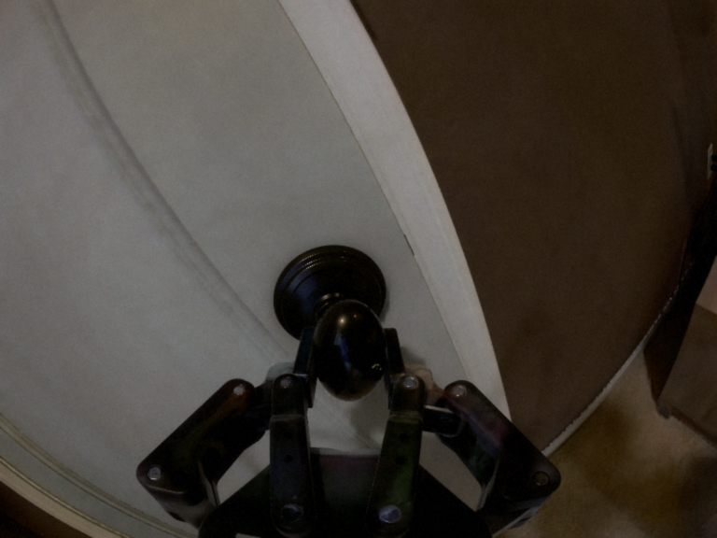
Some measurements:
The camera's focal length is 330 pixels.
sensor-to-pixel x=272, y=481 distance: 0.075 m
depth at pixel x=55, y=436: 0.212 m
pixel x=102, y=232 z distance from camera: 0.154 m
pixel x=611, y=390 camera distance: 0.740 m
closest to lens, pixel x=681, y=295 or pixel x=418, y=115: Pixel x=418, y=115
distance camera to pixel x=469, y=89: 0.258 m
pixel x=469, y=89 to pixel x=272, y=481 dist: 0.315 m
